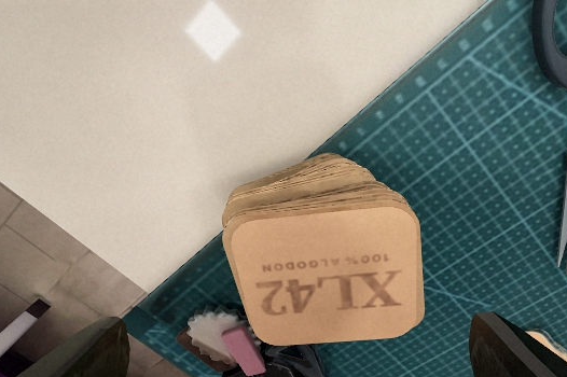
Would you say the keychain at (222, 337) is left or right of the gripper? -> Left
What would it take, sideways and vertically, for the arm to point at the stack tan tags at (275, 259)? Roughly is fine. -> Left by 1 cm, then up by 1 cm
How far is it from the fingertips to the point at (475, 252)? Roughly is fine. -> 13 cm
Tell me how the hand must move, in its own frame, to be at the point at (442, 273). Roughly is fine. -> Right by 7 cm, then down by 2 cm, then forward by 10 cm
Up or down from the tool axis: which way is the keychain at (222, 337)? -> Down
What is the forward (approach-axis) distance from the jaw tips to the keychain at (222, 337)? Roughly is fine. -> 9 cm
